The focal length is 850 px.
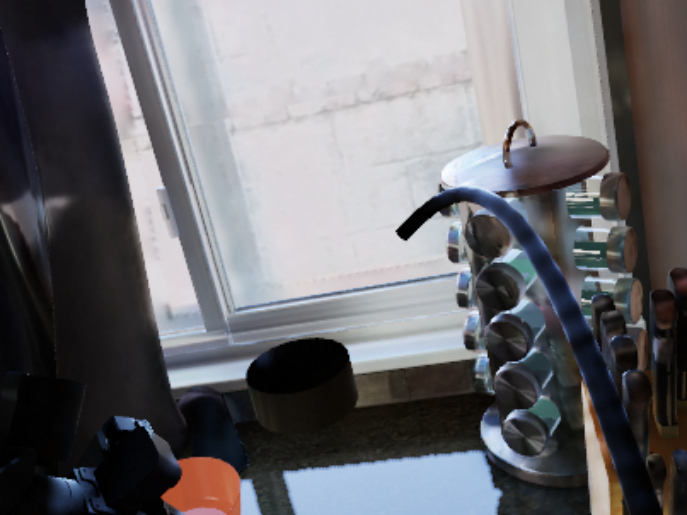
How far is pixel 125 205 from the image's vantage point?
0.943 m

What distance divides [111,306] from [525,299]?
455mm

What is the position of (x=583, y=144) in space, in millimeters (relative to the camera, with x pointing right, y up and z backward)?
(240, 115, -884)

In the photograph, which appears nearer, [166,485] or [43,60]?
[166,485]

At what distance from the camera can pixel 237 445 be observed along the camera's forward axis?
1084 millimetres

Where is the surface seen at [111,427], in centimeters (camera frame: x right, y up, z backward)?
(-19.1, -13.9, -69.1)

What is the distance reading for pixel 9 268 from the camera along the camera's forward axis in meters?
0.996

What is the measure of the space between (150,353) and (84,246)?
14.5 centimetres

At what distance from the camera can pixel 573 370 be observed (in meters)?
0.899

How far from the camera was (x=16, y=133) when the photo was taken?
0.976 metres

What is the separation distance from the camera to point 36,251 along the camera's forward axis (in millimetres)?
964

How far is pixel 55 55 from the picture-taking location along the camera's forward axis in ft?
2.921

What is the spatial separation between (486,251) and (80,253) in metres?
0.451

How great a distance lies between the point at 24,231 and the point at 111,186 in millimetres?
117

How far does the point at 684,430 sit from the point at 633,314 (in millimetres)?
226

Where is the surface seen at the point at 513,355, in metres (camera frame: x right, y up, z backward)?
(0.165, -0.095, -0.865)

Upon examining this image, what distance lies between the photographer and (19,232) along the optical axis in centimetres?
94.4

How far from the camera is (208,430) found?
42.67 inches

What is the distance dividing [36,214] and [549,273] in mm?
882
